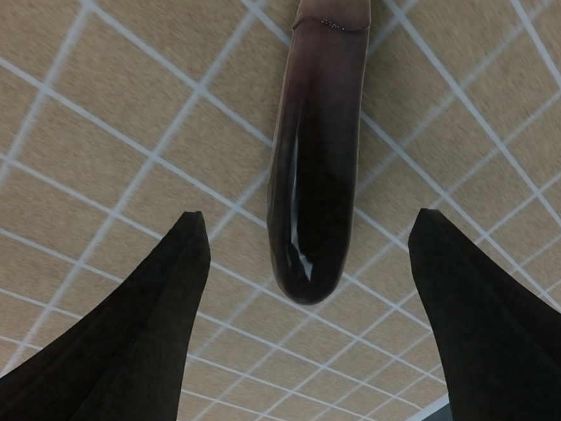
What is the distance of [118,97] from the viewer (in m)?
0.133

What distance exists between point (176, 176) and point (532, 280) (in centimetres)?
26.0

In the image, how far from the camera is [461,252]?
8.6cm

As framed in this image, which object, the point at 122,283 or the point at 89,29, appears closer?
the point at 122,283

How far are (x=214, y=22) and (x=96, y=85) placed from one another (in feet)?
0.182

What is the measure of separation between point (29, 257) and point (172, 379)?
132 mm

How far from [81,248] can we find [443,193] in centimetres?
20.4

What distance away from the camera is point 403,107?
0.490 ft

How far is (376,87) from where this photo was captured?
0.143 metres

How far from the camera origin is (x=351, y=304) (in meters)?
0.217

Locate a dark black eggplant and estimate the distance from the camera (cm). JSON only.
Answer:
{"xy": [337, 34], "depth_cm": 10.4}

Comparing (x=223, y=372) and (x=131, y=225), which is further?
(x=223, y=372)

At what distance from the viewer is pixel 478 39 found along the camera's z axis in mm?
137

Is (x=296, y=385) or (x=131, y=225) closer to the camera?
(x=131, y=225)

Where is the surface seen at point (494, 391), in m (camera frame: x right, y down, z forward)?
(0.049, 0.041, 0.070)

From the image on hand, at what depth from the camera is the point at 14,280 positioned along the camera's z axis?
17.2 centimetres

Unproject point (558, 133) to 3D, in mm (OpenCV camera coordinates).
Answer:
(155, -43, 166)

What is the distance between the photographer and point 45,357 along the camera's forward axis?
61 mm
